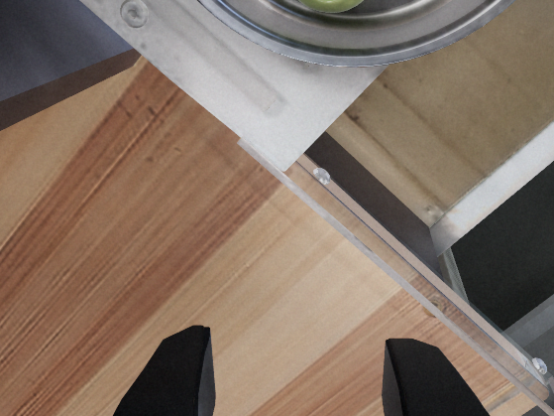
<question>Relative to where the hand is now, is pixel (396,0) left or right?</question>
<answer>Should be right.</answer>
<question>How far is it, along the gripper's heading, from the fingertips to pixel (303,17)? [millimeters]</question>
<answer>Approx. 40 mm.</answer>
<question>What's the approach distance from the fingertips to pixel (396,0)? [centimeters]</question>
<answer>3.9 cm from the fingertips.</answer>
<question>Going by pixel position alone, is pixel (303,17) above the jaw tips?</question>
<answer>Yes.</answer>
